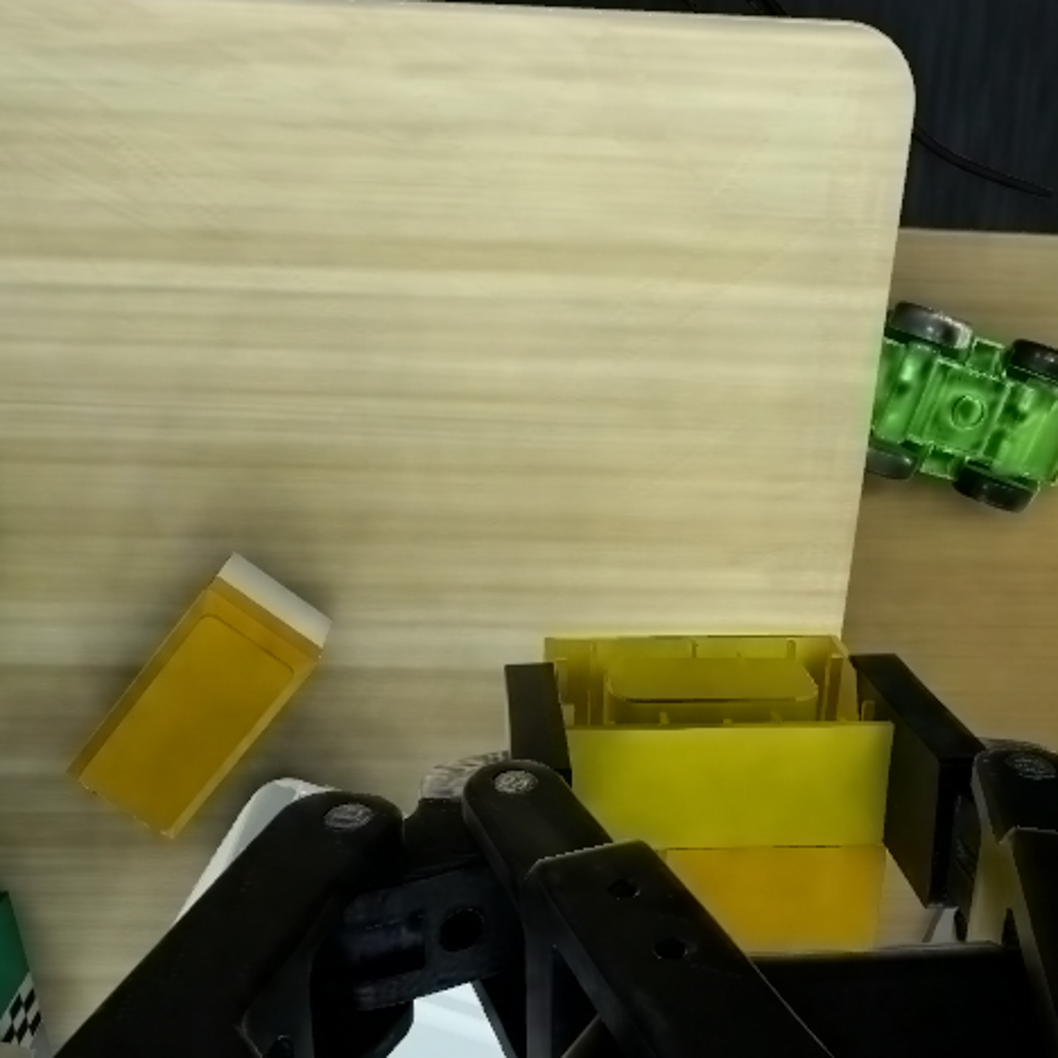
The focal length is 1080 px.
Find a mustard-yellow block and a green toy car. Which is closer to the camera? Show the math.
Mustard-yellow block: pixel (193, 695), depth ≈ 26.2 cm
Green toy car: pixel (998, 403), depth ≈ 39.8 cm
Compare the depths: 26.2 < 39.8
Closer to the camera: mustard-yellow block
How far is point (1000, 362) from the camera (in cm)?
39.7
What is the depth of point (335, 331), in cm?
26.6
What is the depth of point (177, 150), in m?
0.25
